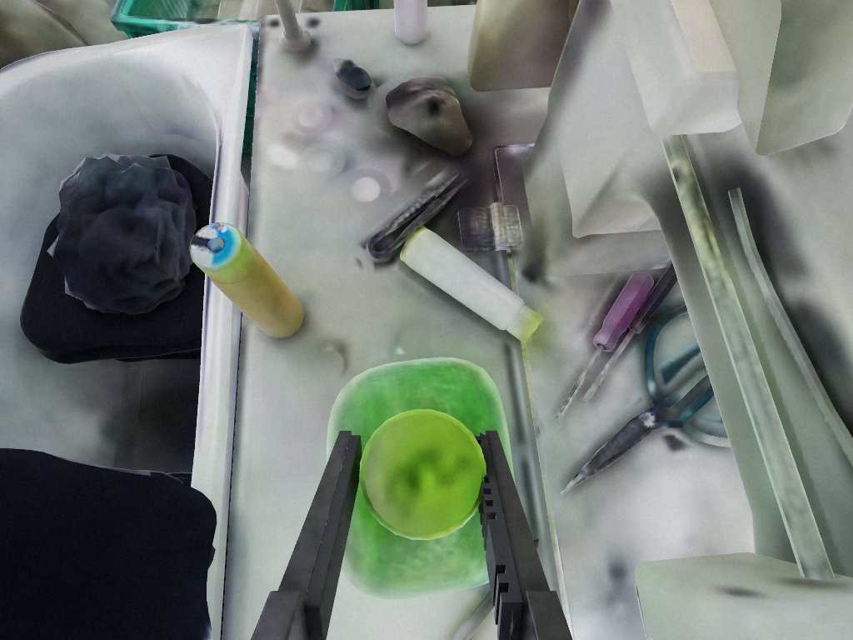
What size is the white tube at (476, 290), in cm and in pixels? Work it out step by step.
Real span ≈ 12.3 cm
Opposite edges: (407, 239), (533, 333)
Span in pixels = √((533 − 407)² + (333 − 239)²) = 157 px
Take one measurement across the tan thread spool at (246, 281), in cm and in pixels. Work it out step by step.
Real span ≈ 3.3 cm
Opposite edges: (229, 298), (266, 262)
Span in pixels = √((266 − 229)² + (298 − 262)²) = 52 px
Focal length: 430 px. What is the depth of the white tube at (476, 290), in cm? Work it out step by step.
Distance from the camera = focal length × real span / span in pixels = 430 × 12.3 / 157 = 33.7 cm
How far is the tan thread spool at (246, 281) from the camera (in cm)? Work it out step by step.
Distance from the camera = focal length × real span / span in pixels = 430 × 3.3 / 52 = 27.3 cm
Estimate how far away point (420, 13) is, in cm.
43.6
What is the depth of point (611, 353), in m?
0.351
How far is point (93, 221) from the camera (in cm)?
44.5
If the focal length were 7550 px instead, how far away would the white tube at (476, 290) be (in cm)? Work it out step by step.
Distance from the camera = focal length × real span / span in pixels = 7550 × 12.3 / 157 = 591.5 cm
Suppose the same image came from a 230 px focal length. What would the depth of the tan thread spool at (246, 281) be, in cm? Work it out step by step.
Distance from the camera = focal length × real span / span in pixels = 230 × 3.3 / 52 = 14.6 cm
